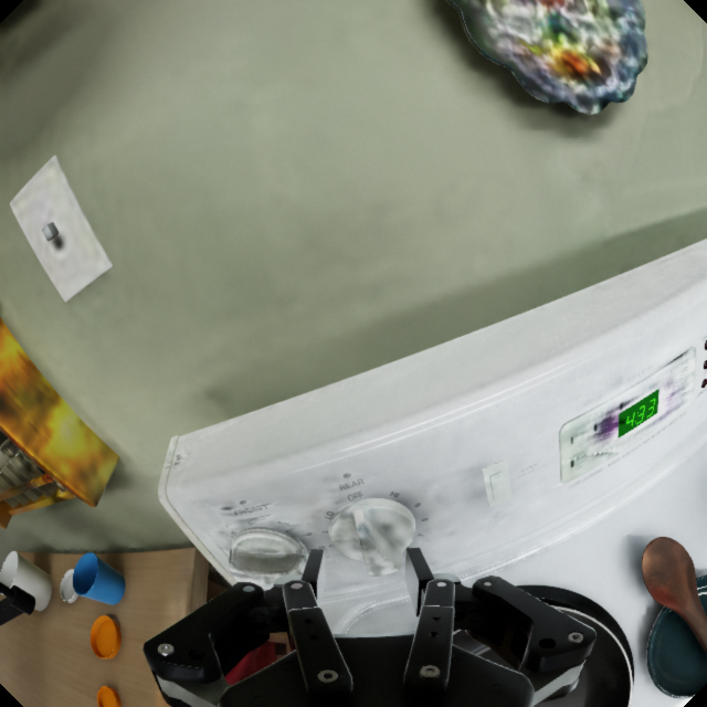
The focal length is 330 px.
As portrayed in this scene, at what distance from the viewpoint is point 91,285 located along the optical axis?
0.710 feet

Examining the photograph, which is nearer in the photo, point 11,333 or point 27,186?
point 27,186

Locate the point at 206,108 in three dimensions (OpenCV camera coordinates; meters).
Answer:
(-0.098, -0.163, 0.164)

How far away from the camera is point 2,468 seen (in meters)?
0.250

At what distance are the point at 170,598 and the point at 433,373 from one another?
0.553m

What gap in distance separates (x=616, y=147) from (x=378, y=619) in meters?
0.531

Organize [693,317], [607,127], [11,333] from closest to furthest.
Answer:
[693,317] < [607,127] < [11,333]

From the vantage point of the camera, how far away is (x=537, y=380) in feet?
0.527

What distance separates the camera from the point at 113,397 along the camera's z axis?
11.15 inches

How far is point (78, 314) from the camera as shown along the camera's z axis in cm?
22.7

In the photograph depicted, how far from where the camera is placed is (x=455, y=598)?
4.08 inches

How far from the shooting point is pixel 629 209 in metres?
0.240

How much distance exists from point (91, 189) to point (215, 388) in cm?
20.9

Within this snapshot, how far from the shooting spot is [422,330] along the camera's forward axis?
29.2cm

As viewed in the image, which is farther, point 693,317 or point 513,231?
point 513,231

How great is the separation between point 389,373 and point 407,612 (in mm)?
270

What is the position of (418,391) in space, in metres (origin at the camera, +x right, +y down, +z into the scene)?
(0.036, 0.021, 0.181)
